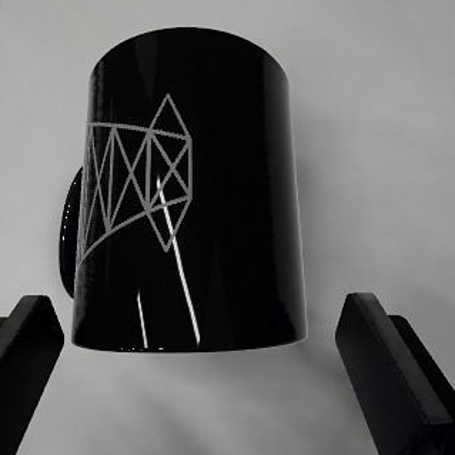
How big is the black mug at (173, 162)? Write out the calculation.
Real span ≈ 9.5 cm
Opposite edges: (164, 28), (187, 353)
Span in the image = sqrt((187 - 164)^2 + (353 - 28)^2) = 326 px
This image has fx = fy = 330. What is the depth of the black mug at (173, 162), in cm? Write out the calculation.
Depth = focal length * real span / span in the image = 330 * 9.5 / 326 = 9.6 cm
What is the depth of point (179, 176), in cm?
9.1
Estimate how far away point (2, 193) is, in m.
0.20
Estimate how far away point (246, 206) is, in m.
0.09
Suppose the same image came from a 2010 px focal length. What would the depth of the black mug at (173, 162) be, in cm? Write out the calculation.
Depth = focal length * real span / span in the image = 2010 * 9.5 / 326 = 58.6 cm
